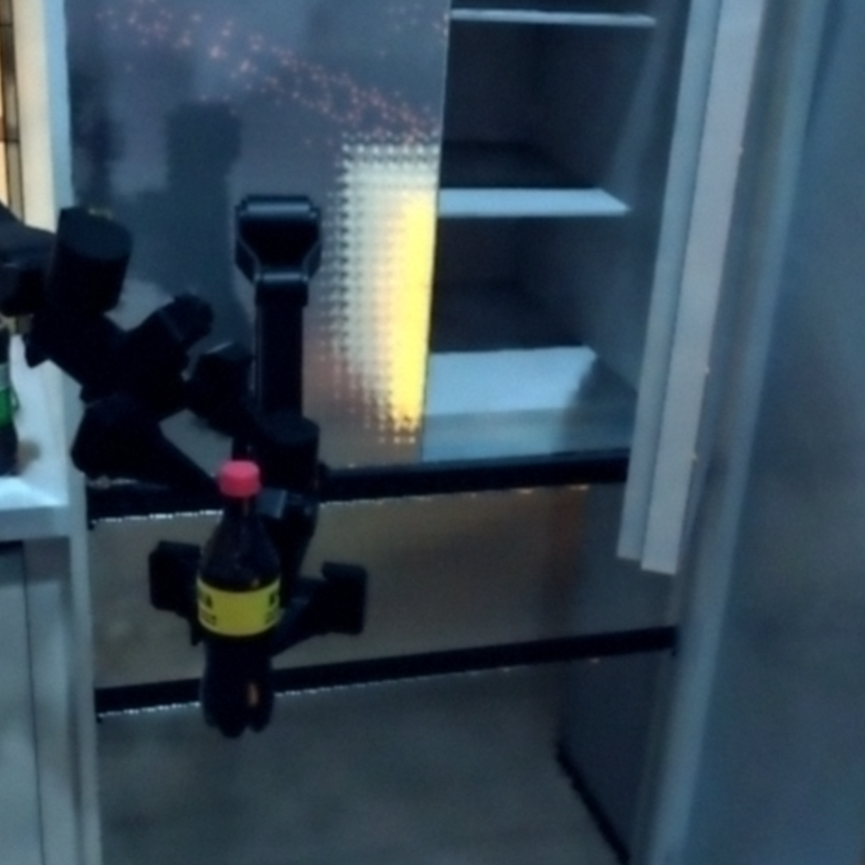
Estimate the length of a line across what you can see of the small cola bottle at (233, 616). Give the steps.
Actual size ≈ 6.2 cm
Edges: (199, 616), (277, 616)
Size in the image = 277 − 199 = 78 px
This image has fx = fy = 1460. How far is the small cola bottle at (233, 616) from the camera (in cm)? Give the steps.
Depth = focal length × actual size / size in the image = 1460 × 6.2 / 78 = 116.1 cm
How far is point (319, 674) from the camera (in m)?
1.945
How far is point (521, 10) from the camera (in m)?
1.880
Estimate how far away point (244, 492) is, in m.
1.134
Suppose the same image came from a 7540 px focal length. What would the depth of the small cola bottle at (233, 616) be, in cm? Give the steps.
Depth = focal length × actual size / size in the image = 7540 × 6.2 / 78 = 599.3 cm
